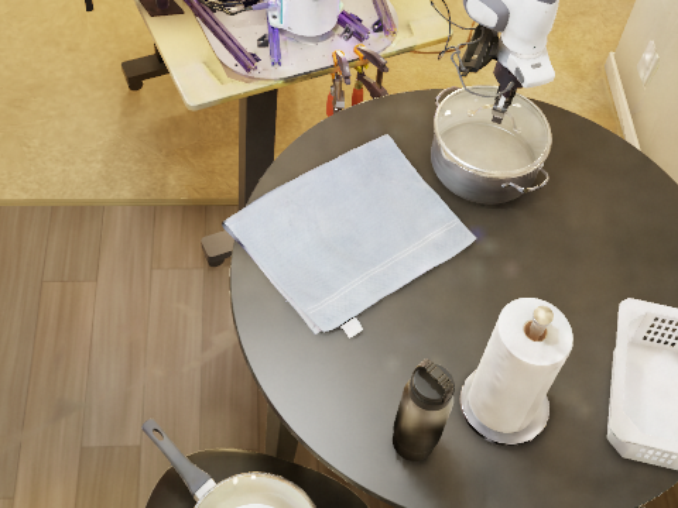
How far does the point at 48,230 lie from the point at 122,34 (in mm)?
835

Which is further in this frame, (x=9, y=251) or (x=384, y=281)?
(x=9, y=251)

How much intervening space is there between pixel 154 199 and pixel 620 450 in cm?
167.6

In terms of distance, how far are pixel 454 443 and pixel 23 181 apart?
5.763 ft

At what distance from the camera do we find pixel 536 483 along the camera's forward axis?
177.2 centimetres

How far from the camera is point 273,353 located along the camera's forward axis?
187.5 cm

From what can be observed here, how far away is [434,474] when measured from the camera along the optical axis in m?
1.765

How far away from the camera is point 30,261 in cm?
282.1

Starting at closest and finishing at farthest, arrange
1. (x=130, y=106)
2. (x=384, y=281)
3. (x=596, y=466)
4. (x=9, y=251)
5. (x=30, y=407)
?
(x=596, y=466), (x=384, y=281), (x=30, y=407), (x=9, y=251), (x=130, y=106)

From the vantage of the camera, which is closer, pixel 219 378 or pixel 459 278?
pixel 459 278

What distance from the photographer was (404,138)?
220.5 cm

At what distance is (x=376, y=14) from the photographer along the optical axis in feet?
7.808

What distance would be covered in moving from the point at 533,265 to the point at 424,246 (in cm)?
23.1

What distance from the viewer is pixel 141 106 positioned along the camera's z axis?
3.178 metres

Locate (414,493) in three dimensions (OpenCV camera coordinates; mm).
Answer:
(135, 427, 1743)

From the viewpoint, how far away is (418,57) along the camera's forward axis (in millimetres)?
3396

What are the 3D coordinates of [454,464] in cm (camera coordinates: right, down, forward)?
(20.9, 38.4, 177.9)
